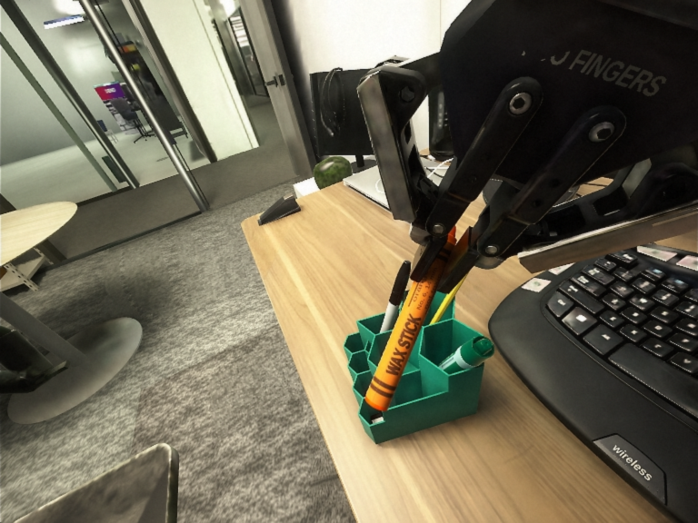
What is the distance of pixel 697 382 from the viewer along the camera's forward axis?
0.749 feet

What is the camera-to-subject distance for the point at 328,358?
36.4 centimetres

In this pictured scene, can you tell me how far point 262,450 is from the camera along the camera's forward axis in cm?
99.3

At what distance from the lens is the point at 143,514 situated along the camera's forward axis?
266mm

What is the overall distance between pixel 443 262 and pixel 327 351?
25.3 centimetres

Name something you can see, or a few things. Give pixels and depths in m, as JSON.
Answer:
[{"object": "orange cylinder", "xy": [404, 324], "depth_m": 0.163}]

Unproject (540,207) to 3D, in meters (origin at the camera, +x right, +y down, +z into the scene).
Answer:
(0.072, -0.020, 0.106)

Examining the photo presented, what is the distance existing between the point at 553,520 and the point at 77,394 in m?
1.861

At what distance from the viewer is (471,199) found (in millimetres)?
113

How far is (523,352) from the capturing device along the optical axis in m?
0.300

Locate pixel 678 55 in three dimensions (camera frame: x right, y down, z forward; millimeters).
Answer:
(86, -54, 74)

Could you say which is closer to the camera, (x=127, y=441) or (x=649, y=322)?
(x=649, y=322)

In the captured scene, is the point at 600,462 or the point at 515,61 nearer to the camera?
the point at 515,61

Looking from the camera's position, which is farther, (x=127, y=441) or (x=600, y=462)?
(x=127, y=441)

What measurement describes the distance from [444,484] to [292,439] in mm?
921

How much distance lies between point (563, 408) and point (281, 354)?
119.5 centimetres

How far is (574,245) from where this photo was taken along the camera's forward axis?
0.112m

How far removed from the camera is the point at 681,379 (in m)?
0.234
